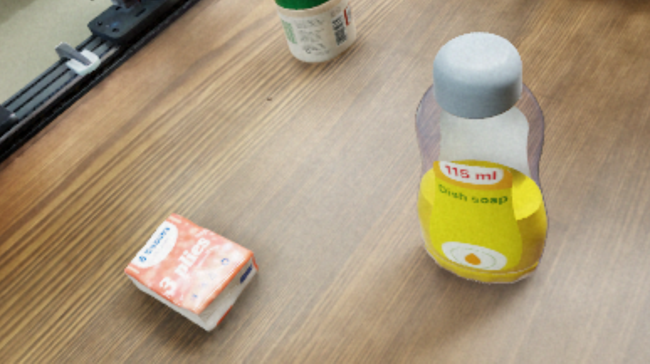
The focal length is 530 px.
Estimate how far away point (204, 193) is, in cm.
42.3
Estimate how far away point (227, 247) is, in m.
0.35
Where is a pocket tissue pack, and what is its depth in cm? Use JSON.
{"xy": [182, 274], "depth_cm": 33.8}
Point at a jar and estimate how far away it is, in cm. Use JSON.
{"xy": [333, 26], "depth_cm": 46.5}
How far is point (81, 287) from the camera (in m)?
0.39
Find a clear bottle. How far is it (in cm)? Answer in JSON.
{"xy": [486, 190], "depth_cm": 24.5}
